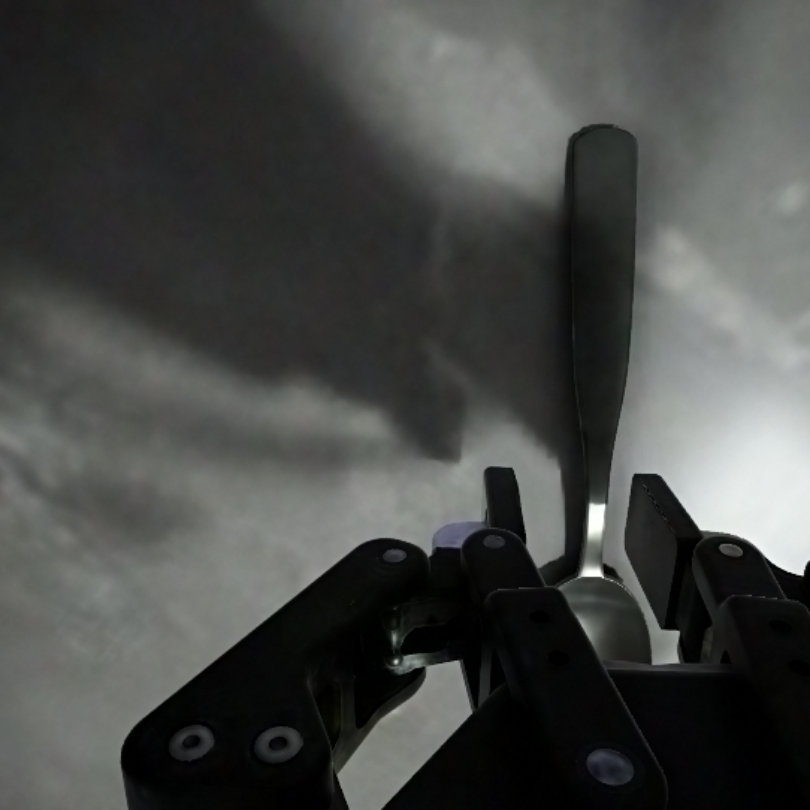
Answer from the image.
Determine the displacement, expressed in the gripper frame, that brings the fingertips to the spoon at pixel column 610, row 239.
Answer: Right by 0.9 centimetres / up by 6.5 centimetres / forward by 1.5 centimetres.
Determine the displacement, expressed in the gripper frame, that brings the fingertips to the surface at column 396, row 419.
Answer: Left by 4.6 centimetres / up by 1.5 centimetres / forward by 2.3 centimetres.
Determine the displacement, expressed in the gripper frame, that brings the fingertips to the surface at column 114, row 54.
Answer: Left by 11.0 centimetres / up by 10.7 centimetres / forward by 2.5 centimetres.
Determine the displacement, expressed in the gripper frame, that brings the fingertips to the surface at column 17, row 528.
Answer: Left by 16.3 centimetres / down by 2.0 centimetres / forward by 2.6 centimetres.
